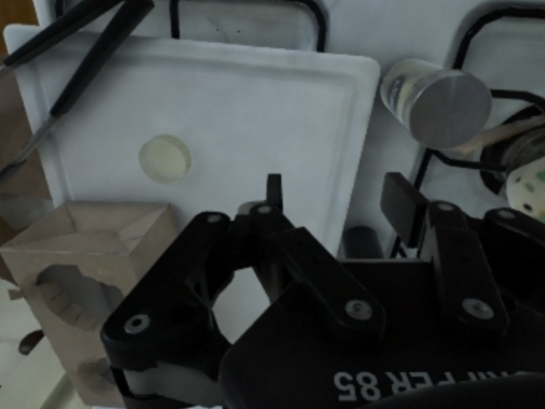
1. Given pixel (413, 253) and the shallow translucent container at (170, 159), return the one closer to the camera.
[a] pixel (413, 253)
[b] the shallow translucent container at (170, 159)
b
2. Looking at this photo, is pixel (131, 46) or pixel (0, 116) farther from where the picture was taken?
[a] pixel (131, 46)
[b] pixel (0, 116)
b
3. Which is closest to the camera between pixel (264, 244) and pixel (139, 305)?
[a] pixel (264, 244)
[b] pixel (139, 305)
b
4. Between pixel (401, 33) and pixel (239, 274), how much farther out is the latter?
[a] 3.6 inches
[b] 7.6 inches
a
